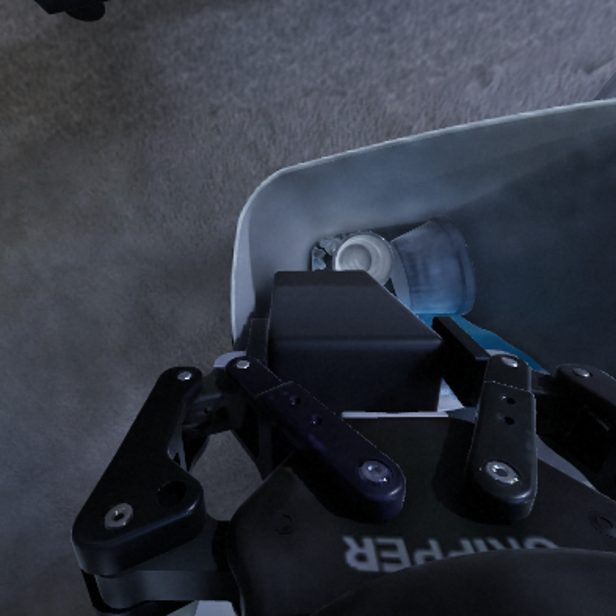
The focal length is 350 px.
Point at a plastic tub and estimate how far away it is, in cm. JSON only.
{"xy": [422, 264], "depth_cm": 38.4}
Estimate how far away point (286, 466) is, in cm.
8.0
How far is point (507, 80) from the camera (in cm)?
43.8
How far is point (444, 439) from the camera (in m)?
0.087
